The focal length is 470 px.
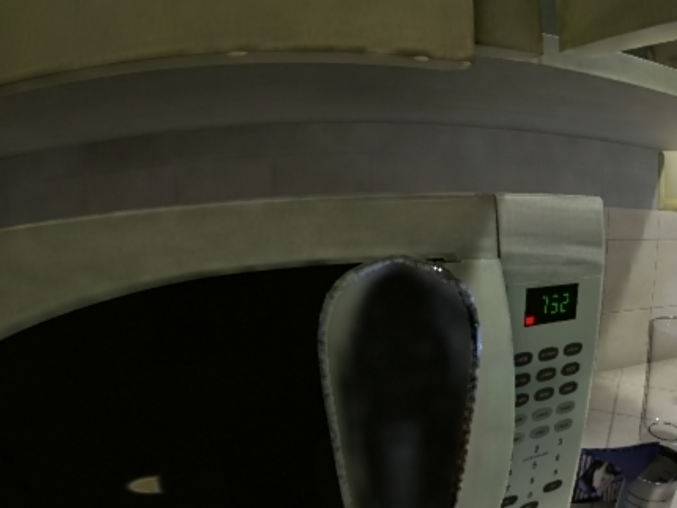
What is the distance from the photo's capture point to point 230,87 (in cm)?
30.2

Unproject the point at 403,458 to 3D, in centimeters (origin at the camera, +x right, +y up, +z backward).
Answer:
(1.0, -3.1, -6.6)

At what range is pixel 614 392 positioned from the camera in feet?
1.778

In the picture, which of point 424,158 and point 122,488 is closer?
point 122,488

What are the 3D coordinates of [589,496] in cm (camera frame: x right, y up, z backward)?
(21.8, -20.8, -32.6)

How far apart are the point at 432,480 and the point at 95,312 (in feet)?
0.526

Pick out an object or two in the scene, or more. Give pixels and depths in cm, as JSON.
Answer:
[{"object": "clear glass container", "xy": [674, 367], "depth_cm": 36.4}, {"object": "small container", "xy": [643, 507], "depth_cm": 27.1}]

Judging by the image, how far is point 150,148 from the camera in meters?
0.484

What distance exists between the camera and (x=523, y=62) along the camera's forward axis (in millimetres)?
237

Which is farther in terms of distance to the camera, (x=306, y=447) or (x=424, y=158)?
(x=424, y=158)

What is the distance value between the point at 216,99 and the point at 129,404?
241mm

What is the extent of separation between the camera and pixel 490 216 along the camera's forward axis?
216 millimetres

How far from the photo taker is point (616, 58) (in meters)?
0.243

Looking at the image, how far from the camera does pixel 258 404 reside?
19.7 cm

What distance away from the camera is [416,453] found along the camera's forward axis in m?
0.066

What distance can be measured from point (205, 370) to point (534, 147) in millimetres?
510

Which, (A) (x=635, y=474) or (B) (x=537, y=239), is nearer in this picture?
(B) (x=537, y=239)

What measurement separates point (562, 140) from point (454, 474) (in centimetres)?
59.3
